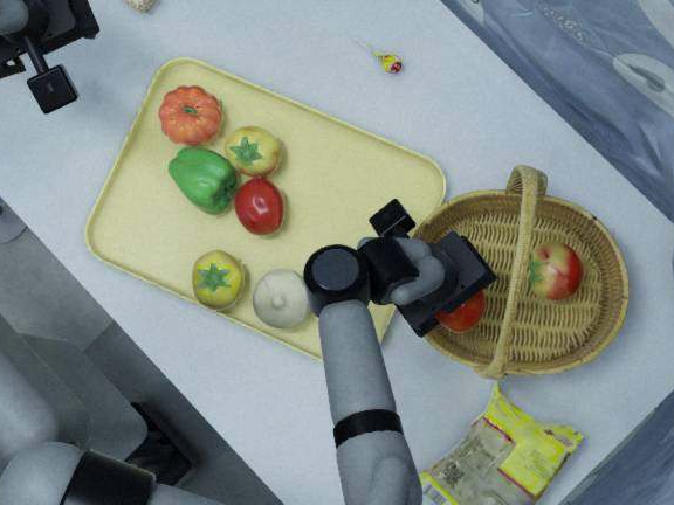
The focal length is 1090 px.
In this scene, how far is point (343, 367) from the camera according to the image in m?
1.01

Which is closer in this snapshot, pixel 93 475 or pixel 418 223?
pixel 93 475

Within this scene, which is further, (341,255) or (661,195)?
(661,195)

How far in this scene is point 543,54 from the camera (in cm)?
136.2

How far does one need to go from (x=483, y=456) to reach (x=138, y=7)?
74.7 cm

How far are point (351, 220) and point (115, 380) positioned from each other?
76.1 cm

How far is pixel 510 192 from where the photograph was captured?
1331 mm

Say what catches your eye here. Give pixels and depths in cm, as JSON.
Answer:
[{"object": "pale round vegetable", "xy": [289, 309], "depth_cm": 136.3}, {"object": "green bell pepper", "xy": [210, 193], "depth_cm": 140.0}, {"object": "orange pumpkin", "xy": [178, 120], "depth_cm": 141.7}]

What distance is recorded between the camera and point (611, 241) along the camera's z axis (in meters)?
1.31

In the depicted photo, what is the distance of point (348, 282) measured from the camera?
105.1 cm

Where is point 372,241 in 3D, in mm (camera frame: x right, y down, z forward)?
(36, -11, 1105)

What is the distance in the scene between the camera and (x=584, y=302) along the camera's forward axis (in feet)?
4.53

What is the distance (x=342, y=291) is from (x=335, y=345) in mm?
56

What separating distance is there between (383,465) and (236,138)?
1.930 feet

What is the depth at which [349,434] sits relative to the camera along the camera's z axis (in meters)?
0.98

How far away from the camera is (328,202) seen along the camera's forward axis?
1439mm

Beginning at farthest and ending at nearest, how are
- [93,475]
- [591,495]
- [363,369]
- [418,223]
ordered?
[591,495] → [418,223] → [363,369] → [93,475]

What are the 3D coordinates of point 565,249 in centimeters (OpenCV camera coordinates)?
(28.2, -0.4, 133.4)
